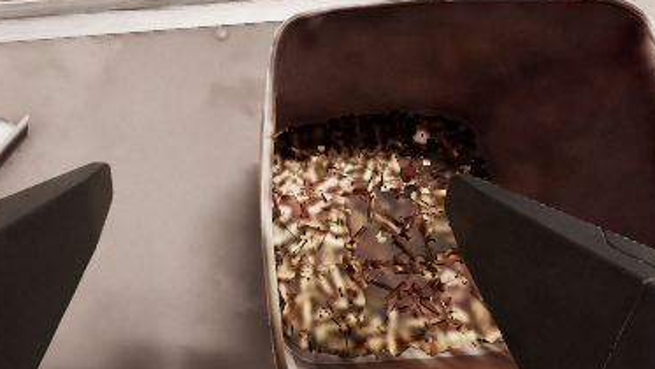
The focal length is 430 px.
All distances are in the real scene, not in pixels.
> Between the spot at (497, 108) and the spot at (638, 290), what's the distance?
Approximately 14.7 cm.
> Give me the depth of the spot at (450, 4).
About 12.7 cm from the camera.
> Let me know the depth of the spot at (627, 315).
The camera is 7.3 cm from the spot at (627, 315).
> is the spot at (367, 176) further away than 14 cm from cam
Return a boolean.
true
